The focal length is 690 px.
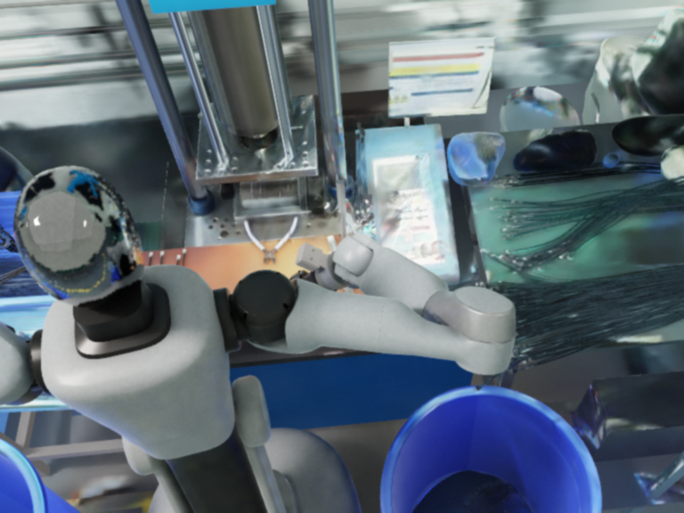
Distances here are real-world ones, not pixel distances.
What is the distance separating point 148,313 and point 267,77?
60.4 cm

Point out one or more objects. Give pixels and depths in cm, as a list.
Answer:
- injection press [244, 31]: 128.0 cm
- blue rounded blob [469, 150]: 181.3 cm

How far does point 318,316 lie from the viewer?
1.07 m

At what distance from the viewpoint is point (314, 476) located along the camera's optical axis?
1.85m

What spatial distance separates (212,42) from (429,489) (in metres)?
1.43

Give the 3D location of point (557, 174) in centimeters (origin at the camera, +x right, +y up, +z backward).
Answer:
(59.4, 22.8, -187.5)

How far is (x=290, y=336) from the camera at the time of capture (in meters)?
1.07

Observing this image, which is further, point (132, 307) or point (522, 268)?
point (522, 268)

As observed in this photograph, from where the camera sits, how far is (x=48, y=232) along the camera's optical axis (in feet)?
2.71

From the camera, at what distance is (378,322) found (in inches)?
41.47

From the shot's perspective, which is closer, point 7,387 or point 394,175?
point 7,387

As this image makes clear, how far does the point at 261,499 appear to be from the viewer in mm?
1557

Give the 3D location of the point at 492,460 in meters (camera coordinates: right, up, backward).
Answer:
(0.443, -0.603, -2.013)

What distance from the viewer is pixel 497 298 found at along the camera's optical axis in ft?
3.45

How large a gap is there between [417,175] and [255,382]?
70.6 centimetres

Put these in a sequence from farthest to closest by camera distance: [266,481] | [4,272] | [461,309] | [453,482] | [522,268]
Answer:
[453,482], [4,272], [522,268], [266,481], [461,309]

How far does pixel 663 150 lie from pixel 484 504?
1.12 metres

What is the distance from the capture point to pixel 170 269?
108.8 centimetres
